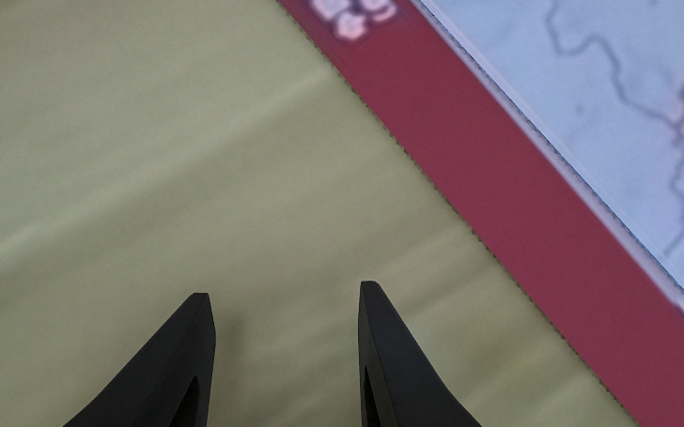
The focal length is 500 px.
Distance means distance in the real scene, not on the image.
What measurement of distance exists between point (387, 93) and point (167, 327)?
0.102 metres

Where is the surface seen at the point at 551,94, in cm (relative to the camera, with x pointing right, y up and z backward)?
(6.5, 3.8, -15.8)

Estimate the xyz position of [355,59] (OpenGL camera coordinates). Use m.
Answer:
(0.004, 0.049, -0.156)

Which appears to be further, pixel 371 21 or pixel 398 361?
pixel 371 21

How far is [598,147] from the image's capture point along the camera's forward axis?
0.157 meters

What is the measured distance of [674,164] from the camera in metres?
0.156

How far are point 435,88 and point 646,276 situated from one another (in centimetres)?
8.5

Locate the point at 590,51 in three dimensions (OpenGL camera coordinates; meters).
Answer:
(0.077, 0.051, -0.157)

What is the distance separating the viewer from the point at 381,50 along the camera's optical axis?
0.518 ft

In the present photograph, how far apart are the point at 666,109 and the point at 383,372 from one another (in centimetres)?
13.9

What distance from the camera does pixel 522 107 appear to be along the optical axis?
0.158m

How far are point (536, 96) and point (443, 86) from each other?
29 mm

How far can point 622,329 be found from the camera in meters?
0.153

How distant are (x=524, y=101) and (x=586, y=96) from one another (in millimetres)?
19

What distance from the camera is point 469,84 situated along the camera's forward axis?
0.523ft

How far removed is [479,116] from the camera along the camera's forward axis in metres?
0.158

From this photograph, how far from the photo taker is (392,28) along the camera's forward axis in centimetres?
15.9

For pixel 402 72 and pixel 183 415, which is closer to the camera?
pixel 183 415

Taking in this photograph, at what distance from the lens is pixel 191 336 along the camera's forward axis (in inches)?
3.29
